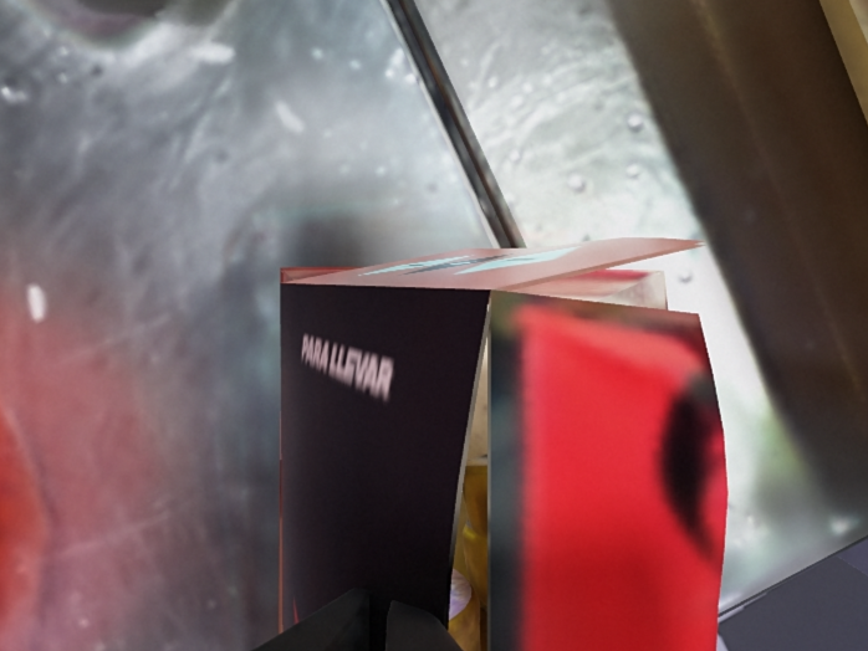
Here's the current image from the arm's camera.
**From the jaws, how far left or right is the surface at (341, 302)?**
10 mm to the left

**Is the surface at (378, 318) within a radius of 35 mm around the gripper fingertips? Answer yes or no.**
no

**50 mm forward along the gripper axis — would that still leave it short of the surface at (341, 302)? Answer yes or no.**
no

**up or down, tool frame, gripper line to the surface at (341, 302), how far**
46 mm up

